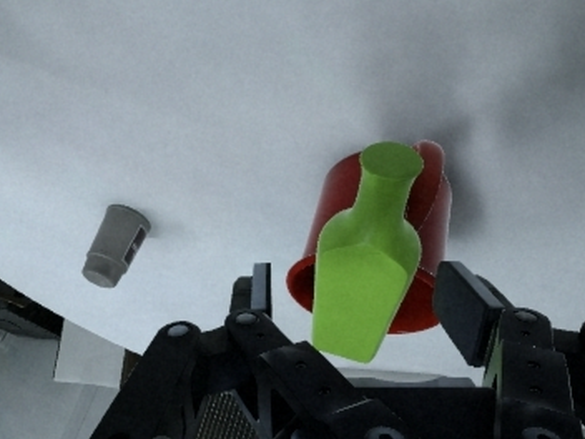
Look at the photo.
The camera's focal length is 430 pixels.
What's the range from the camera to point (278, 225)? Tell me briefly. Looking through the camera, point (278, 225) is about 0.352 m away.
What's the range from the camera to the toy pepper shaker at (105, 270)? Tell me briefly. Looking through the camera, the toy pepper shaker at (105, 270) is about 0.352 m away.
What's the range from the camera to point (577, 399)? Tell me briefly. Looking through the camera, point (577, 399) is about 0.116 m away.
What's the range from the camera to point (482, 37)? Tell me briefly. Looking through the camera, point (482, 37) is about 0.207 m away.
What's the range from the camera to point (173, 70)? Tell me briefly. Looking through the camera, point (173, 70) is about 0.256 m away.
